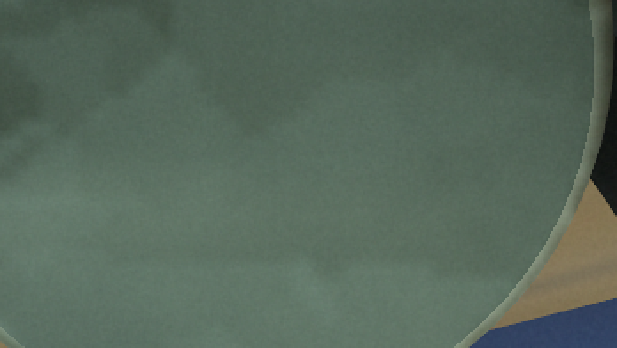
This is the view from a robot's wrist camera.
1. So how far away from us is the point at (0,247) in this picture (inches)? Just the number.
3.9
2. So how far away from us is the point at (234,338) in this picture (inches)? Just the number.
4.1
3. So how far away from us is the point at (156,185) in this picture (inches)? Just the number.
3.9
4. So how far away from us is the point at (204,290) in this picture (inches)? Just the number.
4.1
